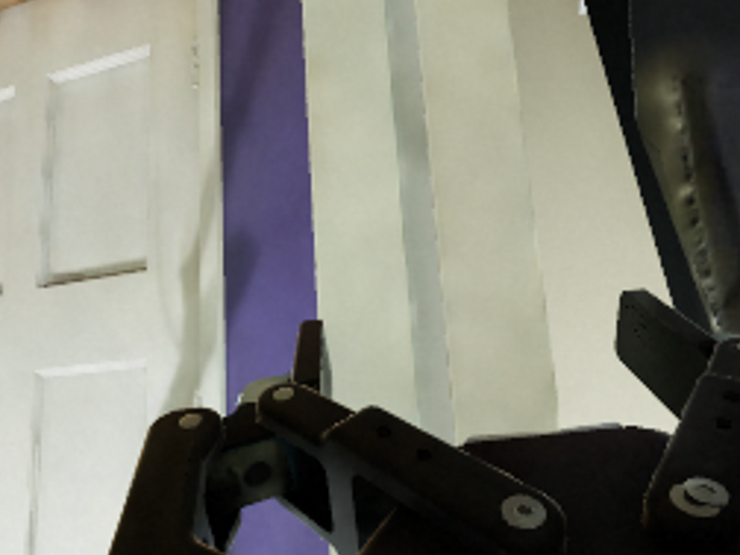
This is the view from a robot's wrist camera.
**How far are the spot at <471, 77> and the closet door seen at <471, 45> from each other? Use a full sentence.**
The distance separating the spot at <471, 77> and the closet door seen at <471, 45> is roughly 1.3 cm.

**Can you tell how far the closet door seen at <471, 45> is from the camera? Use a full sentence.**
Along the camera's viewing axis, the closet door seen at <471, 45> is 21.6 cm out.

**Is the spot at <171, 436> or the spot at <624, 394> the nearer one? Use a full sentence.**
Of the spot at <171, 436> and the spot at <624, 394>, nearest the camera position is the spot at <171, 436>.

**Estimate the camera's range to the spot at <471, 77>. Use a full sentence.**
Relative to the camera, the spot at <471, 77> sits at a depth of 21.3 cm.

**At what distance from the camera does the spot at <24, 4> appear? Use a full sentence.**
Measured from the camera, the spot at <24, 4> is 140.5 cm away.

